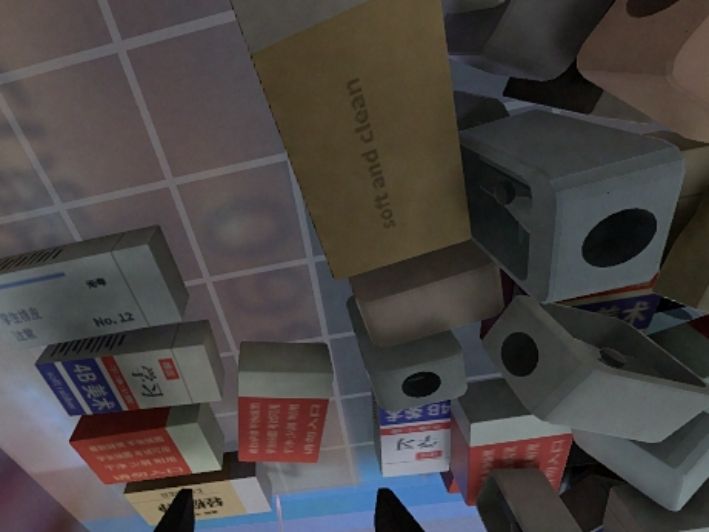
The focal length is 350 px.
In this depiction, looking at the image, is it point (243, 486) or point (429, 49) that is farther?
point (243, 486)

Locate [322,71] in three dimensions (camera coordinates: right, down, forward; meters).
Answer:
(-0.005, -0.028, 0.049)

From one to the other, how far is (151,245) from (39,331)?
0.041 m

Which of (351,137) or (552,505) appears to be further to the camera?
(552,505)

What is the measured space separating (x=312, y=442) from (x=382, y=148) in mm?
98

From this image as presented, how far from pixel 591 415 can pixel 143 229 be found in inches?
3.76

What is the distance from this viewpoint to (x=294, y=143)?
0.175 ft

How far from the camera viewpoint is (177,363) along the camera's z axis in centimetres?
9.0

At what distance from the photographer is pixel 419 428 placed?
4.90 inches

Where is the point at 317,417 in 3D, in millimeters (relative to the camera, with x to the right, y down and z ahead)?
(-14, 46, 111)

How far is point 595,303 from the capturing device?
0.090m

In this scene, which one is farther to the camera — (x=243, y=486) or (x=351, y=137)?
(x=243, y=486)

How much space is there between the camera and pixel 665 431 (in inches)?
3.20

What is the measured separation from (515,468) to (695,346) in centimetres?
5.5

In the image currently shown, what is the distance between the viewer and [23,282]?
0.066 meters

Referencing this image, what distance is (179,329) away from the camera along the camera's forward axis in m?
0.092

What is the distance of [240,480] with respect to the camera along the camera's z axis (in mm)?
125

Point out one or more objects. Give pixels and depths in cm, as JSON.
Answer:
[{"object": "beige eraser", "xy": [354, 77], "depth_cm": 5.0}]
